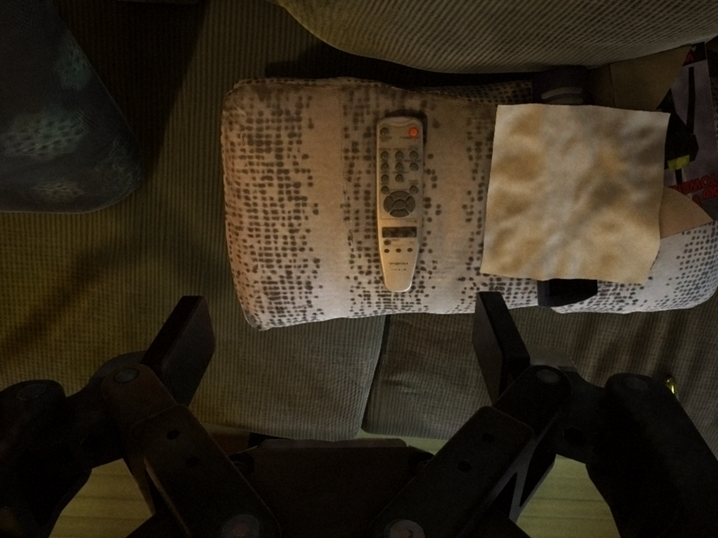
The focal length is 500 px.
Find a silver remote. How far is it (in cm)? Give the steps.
Pixel: (391, 202)
Opposite edges: (399, 115), (399, 292)
Span in the image = 292 − 115 = 177 px
Actual span ≈ 17.0 cm
Depth = focal length × actual span / span in the image = 500 × 17.0 / 177 = 48.0 cm
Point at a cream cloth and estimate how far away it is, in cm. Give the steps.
Pixel: (608, 192)
Opposite edges: (567, 278), (584, 105)
Span in the image = √((584 − 567)² + (278 − 105)²) = 174 px
Actual span ≈ 16.4 cm
Depth = focal length × actual span / span in the image = 500 × 16.4 / 174 = 47.1 cm
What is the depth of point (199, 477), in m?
0.087
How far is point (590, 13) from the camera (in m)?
0.364
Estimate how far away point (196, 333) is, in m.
0.149
